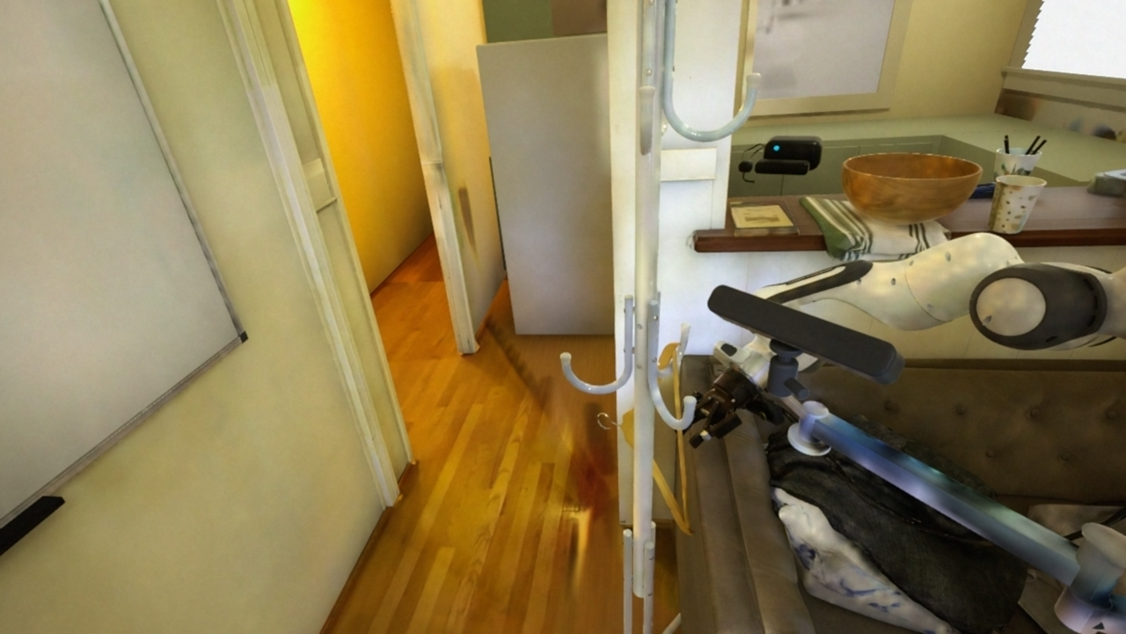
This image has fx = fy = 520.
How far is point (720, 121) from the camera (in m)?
1.209
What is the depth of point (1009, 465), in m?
1.291
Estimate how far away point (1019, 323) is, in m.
0.606
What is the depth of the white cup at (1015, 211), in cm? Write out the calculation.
Actual size ≈ 13.1 cm
Edge pixels: (1012, 233), (1022, 176)
Size in the image = √((1022 - 1012)² + (233 - 176)²) = 58 px
Depth = focal length · actual size / size in the image = 520 · 13.1 / 58 = 117.4 cm
